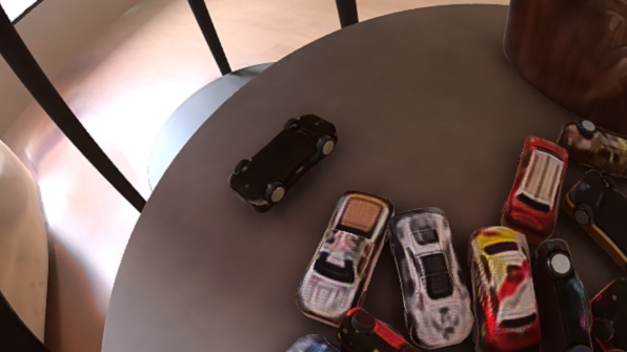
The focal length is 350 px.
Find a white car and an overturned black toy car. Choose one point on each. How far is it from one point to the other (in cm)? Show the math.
White car: pixel (439, 287), depth ~ 14.3 cm
Overturned black toy car: pixel (263, 169), depth ~ 19.0 cm
Difference in the image plane ~ 10.1 cm
Depth difference = 19.0 - 14.3 = 4.7 cm
Straight-line distance = sqrt(difference in the image plane**2 + depth difference**2) = sqrt(10.1**2 + 4.7**2) = 11.1 cm
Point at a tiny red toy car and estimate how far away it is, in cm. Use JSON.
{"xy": [364, 329], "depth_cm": 13.5}
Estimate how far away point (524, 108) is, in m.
0.216
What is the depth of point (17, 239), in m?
0.557
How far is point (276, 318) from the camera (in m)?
0.163
